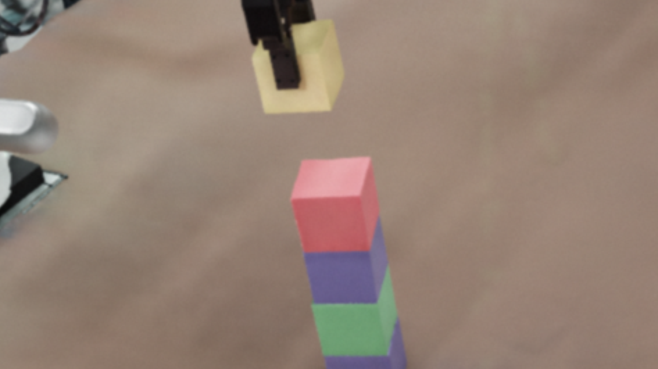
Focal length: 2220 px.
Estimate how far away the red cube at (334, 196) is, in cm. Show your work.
Real size ≈ 8.0 cm
Opposite edges: (332, 159), (337, 250)
Size in the image = √((337 − 332)² + (250 − 159)²) = 91 px
Depth = focal length × real size / size in the image = 2220 × 8.0 / 91 = 195.2 cm
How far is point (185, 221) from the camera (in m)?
2.323
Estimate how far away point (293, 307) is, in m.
2.160
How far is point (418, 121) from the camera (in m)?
2.387
